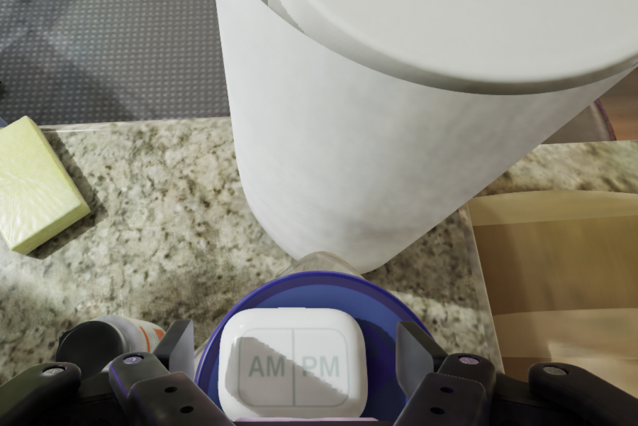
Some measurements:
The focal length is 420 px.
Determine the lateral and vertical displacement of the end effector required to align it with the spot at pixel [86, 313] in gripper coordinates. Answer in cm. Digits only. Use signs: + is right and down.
-16.6, 4.6
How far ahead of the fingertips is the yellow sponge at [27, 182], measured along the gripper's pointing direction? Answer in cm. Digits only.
21.8
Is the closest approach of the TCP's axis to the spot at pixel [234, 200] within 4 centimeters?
nope
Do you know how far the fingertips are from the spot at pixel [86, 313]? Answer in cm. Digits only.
26.3
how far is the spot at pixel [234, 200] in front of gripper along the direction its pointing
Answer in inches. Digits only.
9.2
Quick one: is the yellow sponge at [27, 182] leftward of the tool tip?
yep
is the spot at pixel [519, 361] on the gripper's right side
yep
